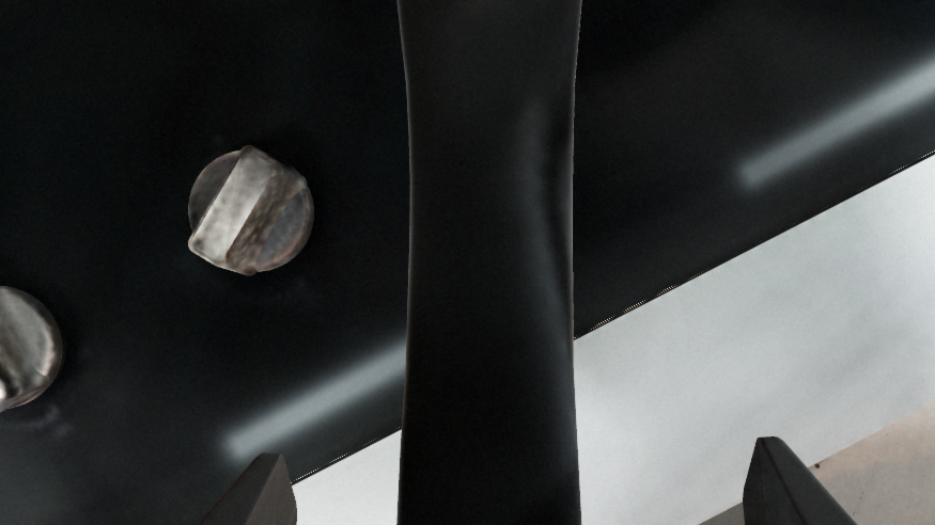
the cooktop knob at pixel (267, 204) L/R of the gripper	left
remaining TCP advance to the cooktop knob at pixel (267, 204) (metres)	0.150
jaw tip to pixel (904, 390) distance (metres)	0.237
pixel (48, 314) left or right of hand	left
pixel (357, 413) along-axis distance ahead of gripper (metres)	0.127
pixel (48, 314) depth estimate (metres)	0.301
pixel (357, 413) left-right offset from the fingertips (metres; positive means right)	-0.056
